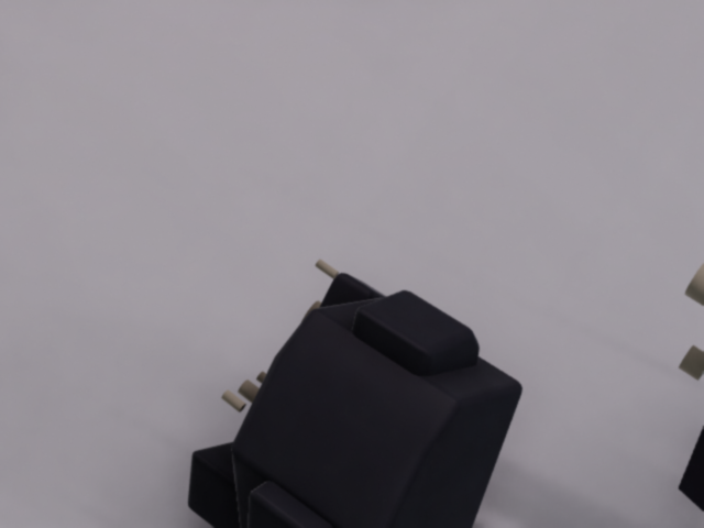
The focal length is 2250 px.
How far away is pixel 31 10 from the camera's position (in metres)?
0.66

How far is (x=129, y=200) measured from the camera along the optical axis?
600mm

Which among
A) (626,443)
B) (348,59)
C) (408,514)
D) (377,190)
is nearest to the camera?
(408,514)

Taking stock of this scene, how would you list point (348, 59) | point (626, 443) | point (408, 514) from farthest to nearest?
point (348, 59) > point (626, 443) > point (408, 514)

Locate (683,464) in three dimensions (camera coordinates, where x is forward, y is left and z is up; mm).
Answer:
(537, -79, -48)

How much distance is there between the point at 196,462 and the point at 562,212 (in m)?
0.15

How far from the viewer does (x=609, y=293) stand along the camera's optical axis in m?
0.58

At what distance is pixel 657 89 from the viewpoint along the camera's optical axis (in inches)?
25.29

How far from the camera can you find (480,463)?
1.618ft

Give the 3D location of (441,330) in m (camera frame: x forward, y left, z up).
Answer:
(0.485, -0.019, -0.014)

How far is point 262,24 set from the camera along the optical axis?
2.161 feet

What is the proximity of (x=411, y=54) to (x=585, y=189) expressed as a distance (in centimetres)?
7.4

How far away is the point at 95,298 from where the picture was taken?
0.57 m

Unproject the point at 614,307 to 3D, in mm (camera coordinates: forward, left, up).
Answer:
(576, -67, -11)

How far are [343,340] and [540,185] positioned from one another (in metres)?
0.14

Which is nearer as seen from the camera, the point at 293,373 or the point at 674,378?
the point at 293,373

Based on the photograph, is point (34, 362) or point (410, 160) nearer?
point (34, 362)

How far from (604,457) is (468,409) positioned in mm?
71

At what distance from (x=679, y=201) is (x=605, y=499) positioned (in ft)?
0.36

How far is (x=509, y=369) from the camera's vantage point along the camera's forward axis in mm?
558

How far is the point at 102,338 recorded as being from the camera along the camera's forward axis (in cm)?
56.1

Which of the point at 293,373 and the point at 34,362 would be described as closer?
the point at 293,373

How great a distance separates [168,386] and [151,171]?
0.08 m
